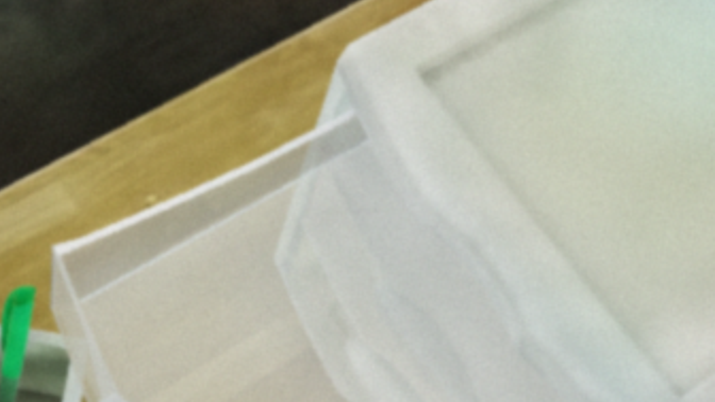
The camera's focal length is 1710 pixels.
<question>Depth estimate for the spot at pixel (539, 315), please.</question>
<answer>81.2 cm</answer>
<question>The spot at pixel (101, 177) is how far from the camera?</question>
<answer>114.7 cm</answer>
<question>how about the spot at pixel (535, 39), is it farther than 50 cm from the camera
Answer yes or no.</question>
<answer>yes</answer>
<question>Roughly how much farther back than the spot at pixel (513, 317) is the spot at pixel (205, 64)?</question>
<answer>127.6 cm</answer>
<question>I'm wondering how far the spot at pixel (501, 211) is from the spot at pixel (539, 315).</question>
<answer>5.6 cm</answer>
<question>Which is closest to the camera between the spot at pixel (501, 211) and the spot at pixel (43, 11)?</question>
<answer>the spot at pixel (501, 211)</answer>
